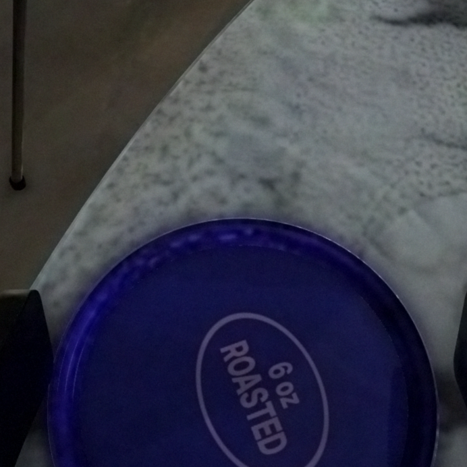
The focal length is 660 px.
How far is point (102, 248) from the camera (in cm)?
16.2
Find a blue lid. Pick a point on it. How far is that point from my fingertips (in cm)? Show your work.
Where the fingertips would meet: pixel (252, 290), depth ~ 14.7 cm
Blue lid: pixel (247, 438), depth ~ 14.2 cm
Ahead = object depth - fingertip depth = 14.2 - 14.7 = -0.5 cm
Right of the fingertips ~ -0.1 cm
Down from the fingertips ~ 3.2 cm
Distance = sqrt(ahead**2 + right**2 + down**2) = sqrt((-0.5)**2 + (-0.1)**2 + 3.2**2) = 3.2 cm
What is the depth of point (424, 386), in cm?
14.9
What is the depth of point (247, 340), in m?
0.152
